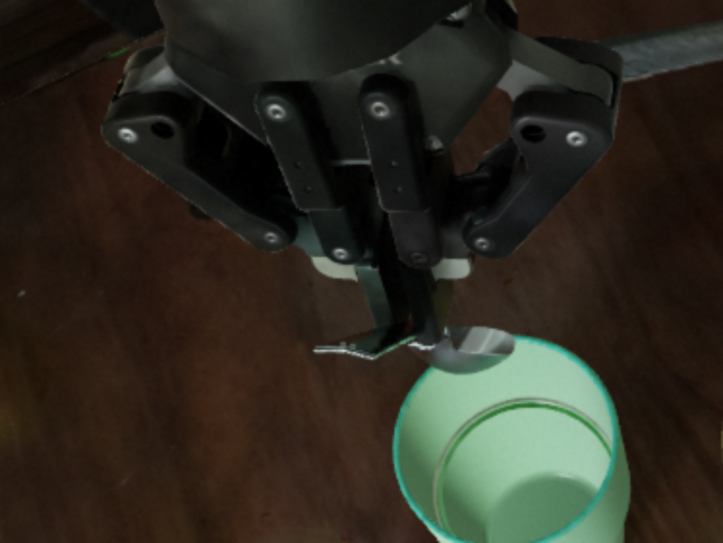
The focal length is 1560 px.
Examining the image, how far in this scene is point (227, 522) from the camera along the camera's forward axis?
29.15 inches

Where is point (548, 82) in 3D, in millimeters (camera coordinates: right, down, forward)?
(43, -44, 361)

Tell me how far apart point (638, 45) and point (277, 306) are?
222 mm

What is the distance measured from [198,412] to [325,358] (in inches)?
2.71

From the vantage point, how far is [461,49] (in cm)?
34.9

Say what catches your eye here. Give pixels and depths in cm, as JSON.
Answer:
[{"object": "spoon", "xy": [459, 352], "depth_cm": 48.5}, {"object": "green cup", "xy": [557, 516], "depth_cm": 69.8}]

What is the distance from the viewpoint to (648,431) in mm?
710

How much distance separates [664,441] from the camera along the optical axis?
0.706 metres

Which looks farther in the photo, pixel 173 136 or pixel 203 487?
pixel 203 487

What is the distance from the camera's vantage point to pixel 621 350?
72.9 centimetres

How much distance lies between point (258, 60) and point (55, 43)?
5.187ft

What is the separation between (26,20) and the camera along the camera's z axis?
1.881 m

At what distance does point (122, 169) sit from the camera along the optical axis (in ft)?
2.755

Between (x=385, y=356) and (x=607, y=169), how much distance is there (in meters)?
0.144

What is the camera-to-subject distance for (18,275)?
32.57 inches

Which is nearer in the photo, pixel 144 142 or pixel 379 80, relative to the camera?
pixel 379 80

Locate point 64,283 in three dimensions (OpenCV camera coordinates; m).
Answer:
(-0.155, 0.006, 0.818)

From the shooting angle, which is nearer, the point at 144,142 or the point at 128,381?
the point at 144,142
